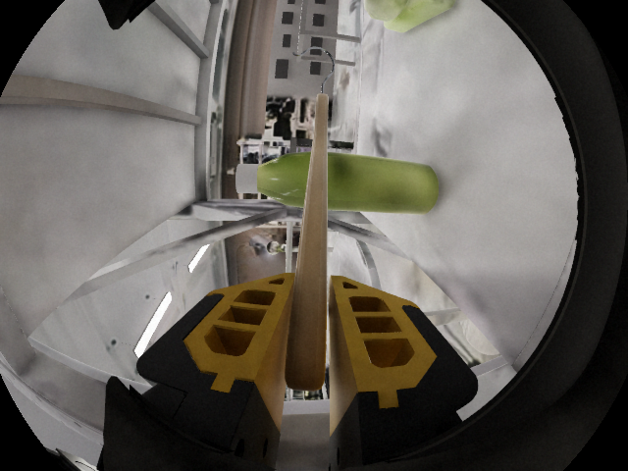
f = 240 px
From where the camera is, is the light wooden clothes hanger near (310,338) the more distant one compared to the green drink bottle near (371,187)? Answer in JSON.
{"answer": false}
From where the camera is, is the surface at (398,221) the more distant one compared to the surface at (113,219)? Answer in JSON.
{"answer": true}
From where the camera is, is the surface at (419,40) the more distant one compared to the surface at (466,304)? Answer in JSON.
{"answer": true}
From where the camera is, is the surface at (338,192) the more distant one compared to the surface at (564,163)? Answer in JSON.
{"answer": true}
I want to know how far the surface at (51,280) is from the camera. [cm] Roughly is fine. Answer in JSON.
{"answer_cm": 12}
